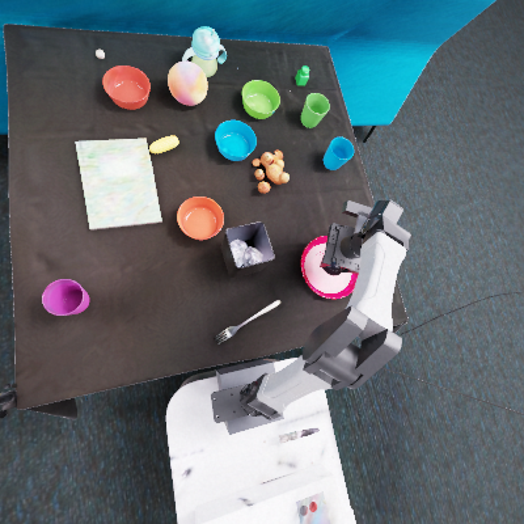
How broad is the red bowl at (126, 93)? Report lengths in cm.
Around 12.6 cm, I'd say.
